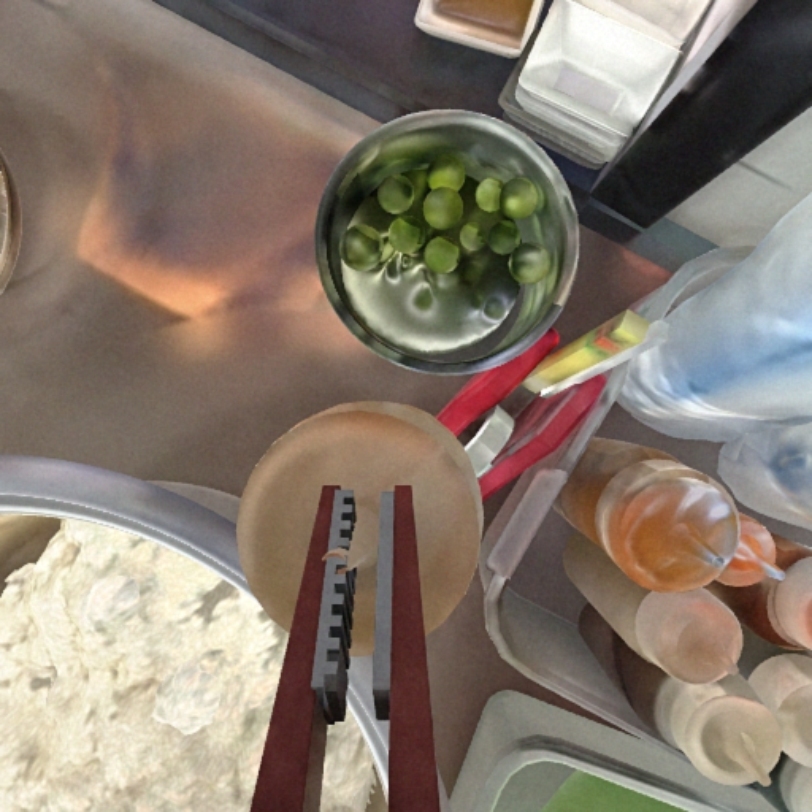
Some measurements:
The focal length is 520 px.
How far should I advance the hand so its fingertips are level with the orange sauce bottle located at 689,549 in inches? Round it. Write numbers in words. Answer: two inches
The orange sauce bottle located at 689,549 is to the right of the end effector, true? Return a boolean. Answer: true
